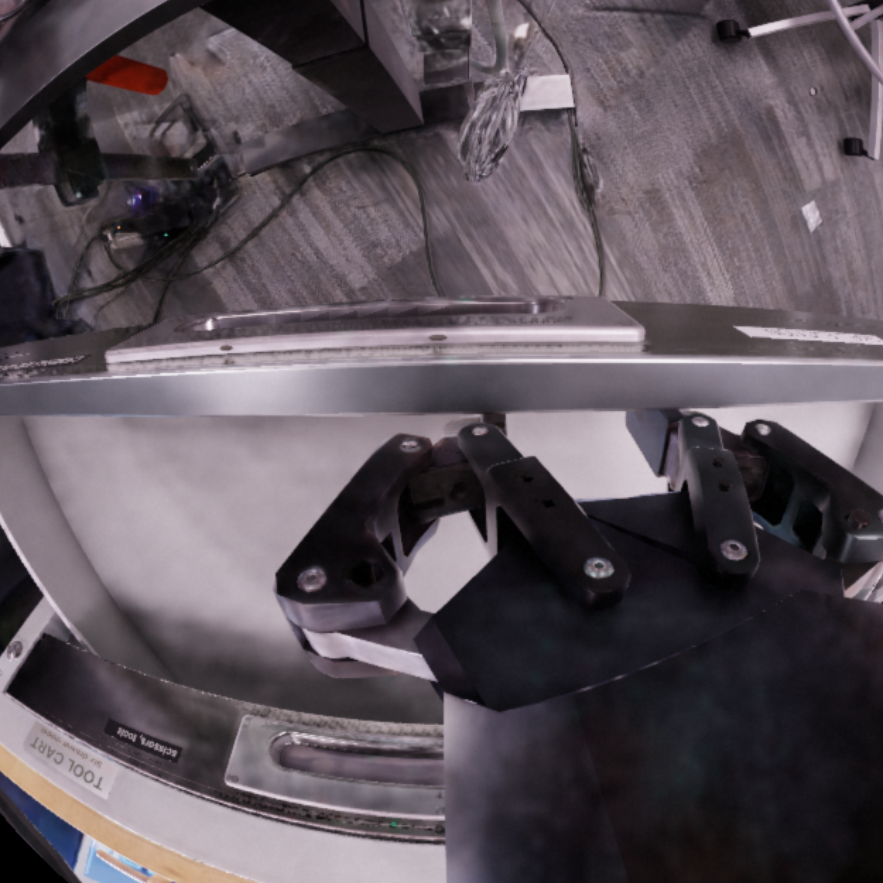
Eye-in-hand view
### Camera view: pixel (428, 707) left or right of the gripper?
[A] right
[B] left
B

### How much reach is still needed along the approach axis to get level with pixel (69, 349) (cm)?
0.6 centimetres

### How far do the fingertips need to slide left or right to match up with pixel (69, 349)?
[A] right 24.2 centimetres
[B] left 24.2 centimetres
B

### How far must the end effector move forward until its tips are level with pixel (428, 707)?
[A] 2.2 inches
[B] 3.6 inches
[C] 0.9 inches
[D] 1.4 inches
D

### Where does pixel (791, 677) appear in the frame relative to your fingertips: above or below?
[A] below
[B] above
A

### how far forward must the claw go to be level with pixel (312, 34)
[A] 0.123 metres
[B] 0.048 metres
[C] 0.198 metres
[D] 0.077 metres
C

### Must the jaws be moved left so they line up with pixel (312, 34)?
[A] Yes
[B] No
A

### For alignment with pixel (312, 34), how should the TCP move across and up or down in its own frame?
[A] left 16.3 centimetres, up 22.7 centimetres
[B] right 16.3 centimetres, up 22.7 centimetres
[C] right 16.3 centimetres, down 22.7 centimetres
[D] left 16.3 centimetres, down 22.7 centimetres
A

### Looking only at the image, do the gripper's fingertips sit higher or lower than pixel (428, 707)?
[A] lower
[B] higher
B

